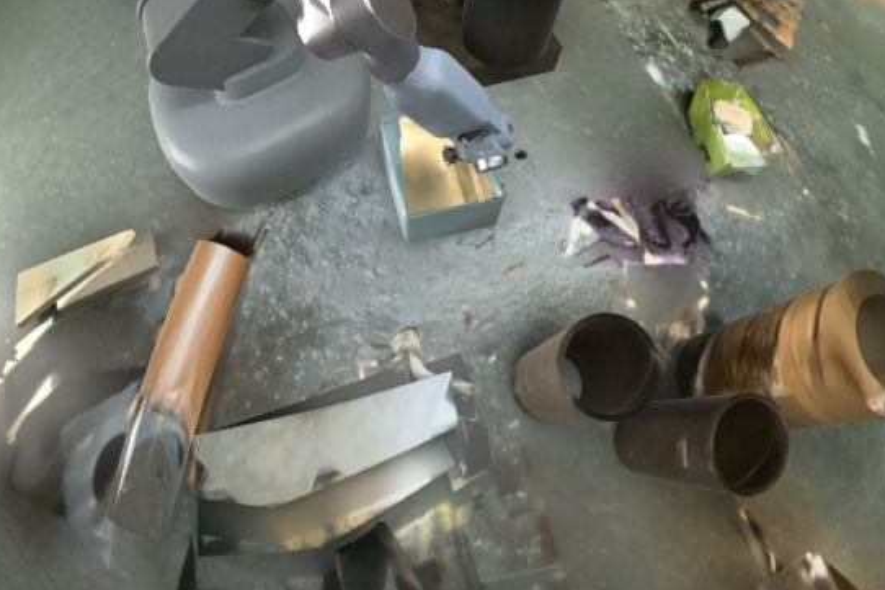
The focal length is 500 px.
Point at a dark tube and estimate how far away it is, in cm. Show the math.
Pixel: (626, 386)
Endpoints: (583, 317), (587, 421)
Apparent size = √((587 − 583)² + (421 − 317)²) = 104 px
True size ≈ 17.0 cm
Distance from the camera = focal length × true size ÷ apparent size = 500 × 17.0 ÷ 104 = 81.7 cm
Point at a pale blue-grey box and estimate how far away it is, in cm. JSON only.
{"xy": [458, 223], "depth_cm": 119.2}
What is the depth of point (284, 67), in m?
1.017
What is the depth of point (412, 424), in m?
0.964
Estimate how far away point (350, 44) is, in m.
0.538
